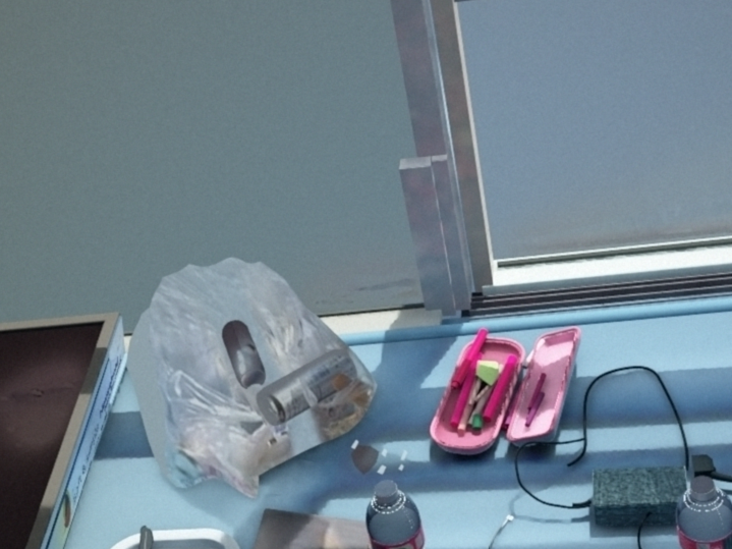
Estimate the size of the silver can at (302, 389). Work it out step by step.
Real size ≈ 15.2 cm
Edge pixels: (261, 412), (353, 361)
Size in the image = √((353 - 261)² + (412 - 361)²) = 105 px
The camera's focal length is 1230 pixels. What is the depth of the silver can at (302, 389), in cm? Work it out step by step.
Depth = focal length · real size / size in the image = 1230 · 15.2 / 105 = 178.1 cm
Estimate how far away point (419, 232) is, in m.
1.905
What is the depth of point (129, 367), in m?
2.014
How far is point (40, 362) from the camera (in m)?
1.946
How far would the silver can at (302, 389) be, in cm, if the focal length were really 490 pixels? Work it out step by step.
Depth = focal length · real size / size in the image = 490 · 15.2 / 105 = 70.9 cm
